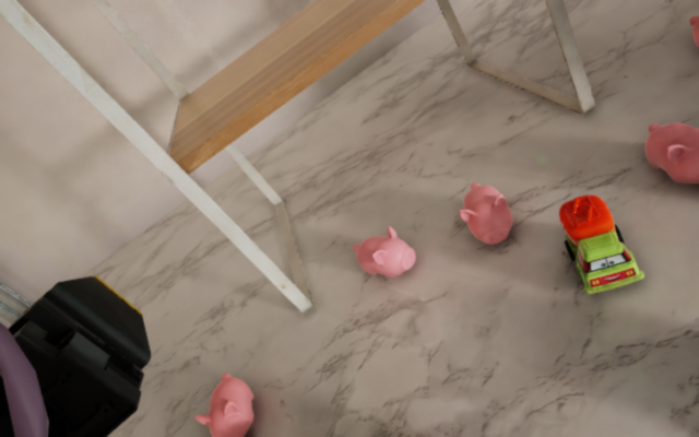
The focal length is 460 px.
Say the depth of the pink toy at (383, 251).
about 35.0 centimetres
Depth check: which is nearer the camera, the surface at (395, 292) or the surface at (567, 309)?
the surface at (567, 309)
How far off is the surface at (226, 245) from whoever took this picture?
about 56.2 centimetres
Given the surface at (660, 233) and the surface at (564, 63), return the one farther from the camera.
the surface at (564, 63)
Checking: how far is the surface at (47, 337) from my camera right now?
about 21.7 centimetres
